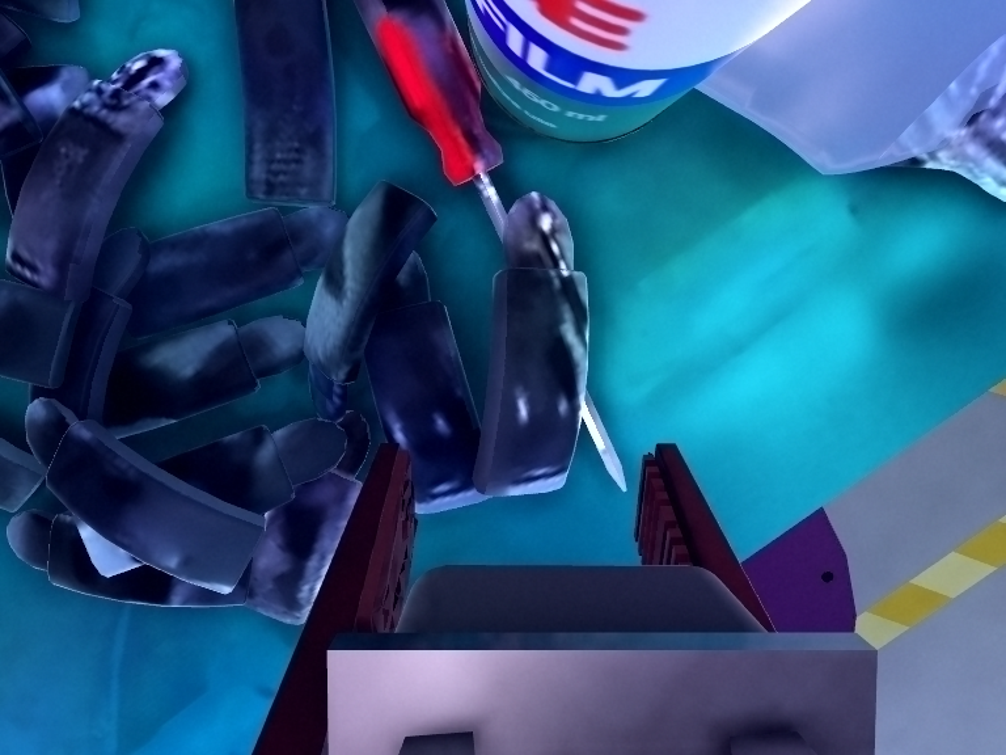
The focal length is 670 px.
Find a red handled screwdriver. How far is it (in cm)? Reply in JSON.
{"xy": [409, 54], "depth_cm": 17.3}
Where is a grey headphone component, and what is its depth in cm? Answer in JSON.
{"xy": [541, 237], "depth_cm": 18.8}
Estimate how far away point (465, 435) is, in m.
0.199
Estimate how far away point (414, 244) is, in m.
0.184
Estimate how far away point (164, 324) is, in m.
0.195
